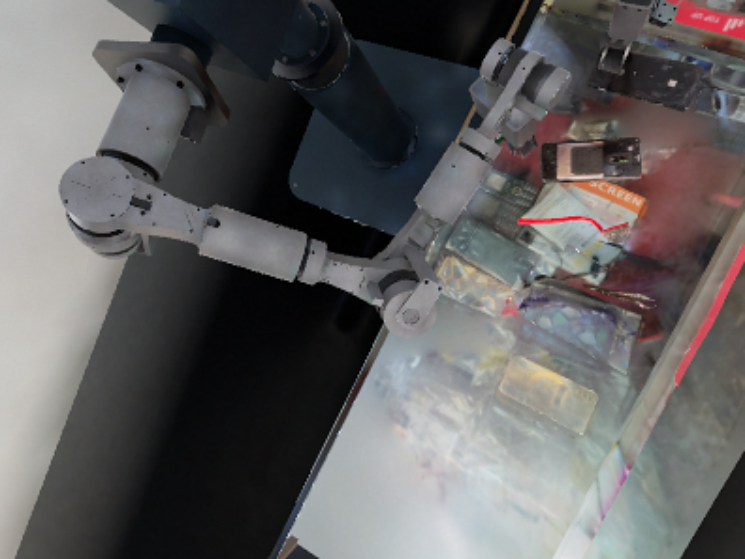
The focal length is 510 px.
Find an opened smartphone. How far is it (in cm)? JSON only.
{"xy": [625, 160], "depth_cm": 86.5}
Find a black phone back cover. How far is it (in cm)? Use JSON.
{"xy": [668, 74], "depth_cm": 85.6}
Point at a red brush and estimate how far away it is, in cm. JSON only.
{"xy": [619, 232], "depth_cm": 85.9}
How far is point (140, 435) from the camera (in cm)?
208.3
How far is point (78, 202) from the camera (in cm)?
53.3
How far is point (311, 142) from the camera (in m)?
1.632
